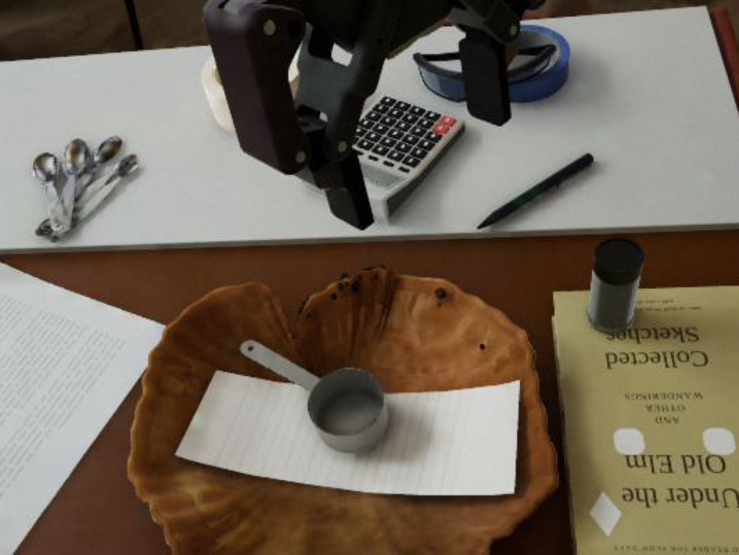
> Is it the white paper strip located at [229, 416] or the eyeglasses located at [436, 75] that's farther from the camera?
The eyeglasses.
> The spot at pixel [106, 164] is how far from the camera, in cm?
Close to 81.7 cm.
> Quick one: depth of the spot at pixel [42, 455], in cm?
It's 62.3 cm away.
> Is the spot at pixel [728, 172] in excess of 130 cm from the lens? True or false?
false
> What distance separates the spot at pixel [720, 547] from the camera, in cm?
That's 48.1 cm.
> Could you estimate how much farther the spot at pixel [225, 203] is from the camera than the spot at pixel [338, 206], in cm?
I'd say 42.9 cm.
> distance from the white paper strip located at [229, 416] to the eyeglasses located at [436, 75], in cm?
~39.0 cm
